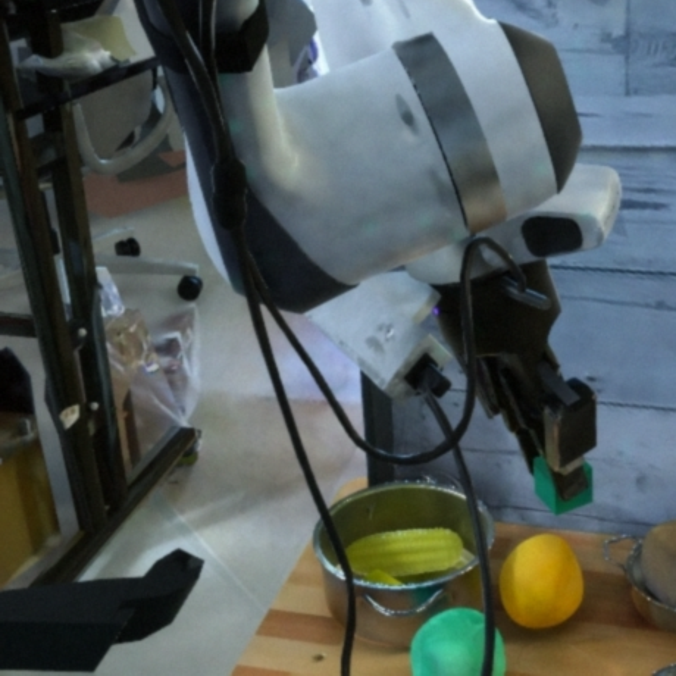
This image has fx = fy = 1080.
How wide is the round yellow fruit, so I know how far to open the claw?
2.4 inches

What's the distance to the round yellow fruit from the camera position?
29.9 inches

